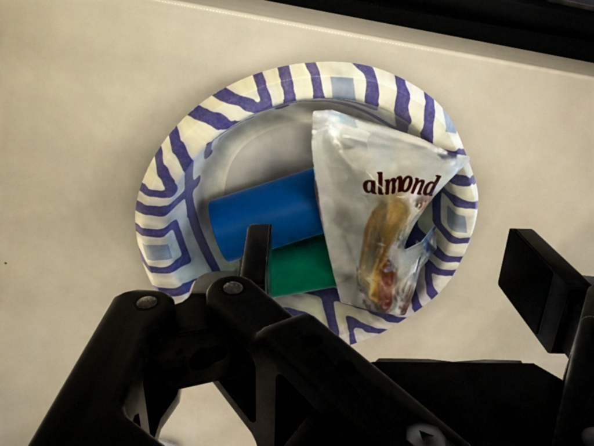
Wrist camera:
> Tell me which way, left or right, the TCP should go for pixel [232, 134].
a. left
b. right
a. left
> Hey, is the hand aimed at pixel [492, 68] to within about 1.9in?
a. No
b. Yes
a. No
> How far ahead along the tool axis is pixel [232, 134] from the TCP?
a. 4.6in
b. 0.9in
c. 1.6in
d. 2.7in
d. 2.7in
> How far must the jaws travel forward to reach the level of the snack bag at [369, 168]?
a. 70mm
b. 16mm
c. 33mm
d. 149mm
c. 33mm
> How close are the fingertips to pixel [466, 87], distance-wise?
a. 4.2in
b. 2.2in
a. 4.2in
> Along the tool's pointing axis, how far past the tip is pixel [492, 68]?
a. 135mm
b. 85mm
b. 85mm
